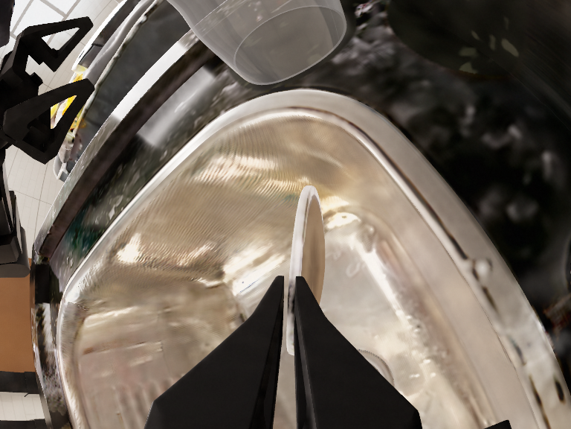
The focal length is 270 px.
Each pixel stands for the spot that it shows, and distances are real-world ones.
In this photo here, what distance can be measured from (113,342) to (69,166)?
0.467m

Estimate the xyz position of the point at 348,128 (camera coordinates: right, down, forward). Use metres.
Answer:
(0.034, -0.046, 0.139)

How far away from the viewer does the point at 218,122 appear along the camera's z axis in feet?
0.619

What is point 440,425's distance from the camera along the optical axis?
20.3cm

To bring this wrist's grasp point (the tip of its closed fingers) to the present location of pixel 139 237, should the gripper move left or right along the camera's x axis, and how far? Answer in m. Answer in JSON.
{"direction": "left", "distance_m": 0.142}

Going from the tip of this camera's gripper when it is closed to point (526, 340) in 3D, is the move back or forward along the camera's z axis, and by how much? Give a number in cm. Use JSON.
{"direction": "back", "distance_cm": 4.1}

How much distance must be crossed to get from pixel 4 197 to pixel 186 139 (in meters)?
0.296

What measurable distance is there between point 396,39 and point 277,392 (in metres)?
0.388

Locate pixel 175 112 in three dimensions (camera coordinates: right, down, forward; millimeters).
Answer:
(-104, -97, 232)

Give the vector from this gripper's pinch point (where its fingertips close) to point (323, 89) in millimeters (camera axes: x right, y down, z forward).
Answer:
(22, -107, 44)

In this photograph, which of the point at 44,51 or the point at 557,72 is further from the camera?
the point at 44,51

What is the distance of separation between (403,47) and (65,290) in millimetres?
423

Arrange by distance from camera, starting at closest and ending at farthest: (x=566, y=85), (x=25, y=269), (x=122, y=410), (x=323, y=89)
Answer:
1. (x=566, y=85)
2. (x=323, y=89)
3. (x=122, y=410)
4. (x=25, y=269)

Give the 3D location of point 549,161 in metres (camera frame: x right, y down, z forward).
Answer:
(0.122, -0.024, 0.083)

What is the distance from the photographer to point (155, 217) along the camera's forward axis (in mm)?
226

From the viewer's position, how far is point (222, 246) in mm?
308

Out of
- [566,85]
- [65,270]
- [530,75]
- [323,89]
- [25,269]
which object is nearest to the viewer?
[566,85]

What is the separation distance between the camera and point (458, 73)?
11.6 cm

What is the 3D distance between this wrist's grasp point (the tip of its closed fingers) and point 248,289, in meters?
0.269

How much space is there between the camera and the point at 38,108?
135 mm

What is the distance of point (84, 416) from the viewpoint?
0.211 metres

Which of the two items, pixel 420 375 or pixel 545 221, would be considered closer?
pixel 545 221

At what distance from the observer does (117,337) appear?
0.290 meters

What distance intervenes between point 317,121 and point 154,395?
354 mm

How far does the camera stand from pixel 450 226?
0.327ft

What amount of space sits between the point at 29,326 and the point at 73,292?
5.411 feet

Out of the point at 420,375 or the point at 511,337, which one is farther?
the point at 420,375
